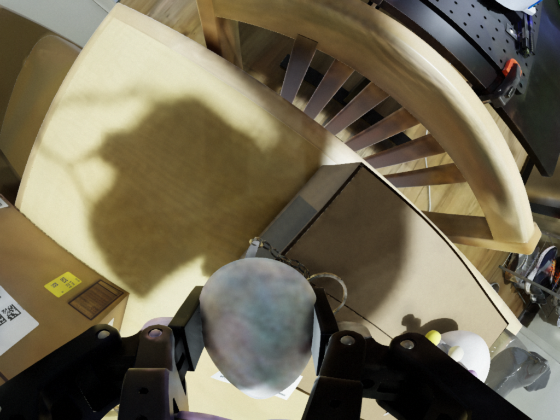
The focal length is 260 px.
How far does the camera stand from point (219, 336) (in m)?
0.09

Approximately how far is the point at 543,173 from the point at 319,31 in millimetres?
436

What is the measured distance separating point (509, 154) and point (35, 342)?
483 millimetres

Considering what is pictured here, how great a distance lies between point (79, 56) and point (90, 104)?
8.9 centimetres

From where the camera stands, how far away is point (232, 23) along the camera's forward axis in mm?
252

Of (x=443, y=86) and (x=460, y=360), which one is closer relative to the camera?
(x=460, y=360)

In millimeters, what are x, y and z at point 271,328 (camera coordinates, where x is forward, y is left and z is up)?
(90, 3, -43)

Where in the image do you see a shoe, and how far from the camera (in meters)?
(547, 259), 0.845 meters

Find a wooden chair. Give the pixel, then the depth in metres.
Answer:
[451,118], 0.197 metres

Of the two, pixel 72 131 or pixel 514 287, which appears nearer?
pixel 72 131

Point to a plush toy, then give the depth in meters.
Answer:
(245, 319), 0.090 meters

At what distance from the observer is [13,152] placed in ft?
1.88

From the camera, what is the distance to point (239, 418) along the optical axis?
34.9 centimetres

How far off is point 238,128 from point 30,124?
0.82 m

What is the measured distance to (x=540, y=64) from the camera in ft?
0.82

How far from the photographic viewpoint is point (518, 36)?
22.5 cm

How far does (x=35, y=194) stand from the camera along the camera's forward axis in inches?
11.28

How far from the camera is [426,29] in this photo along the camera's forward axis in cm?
25.0

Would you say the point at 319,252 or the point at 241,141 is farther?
the point at 241,141

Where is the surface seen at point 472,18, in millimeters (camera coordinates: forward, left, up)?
(233, -272, 271)
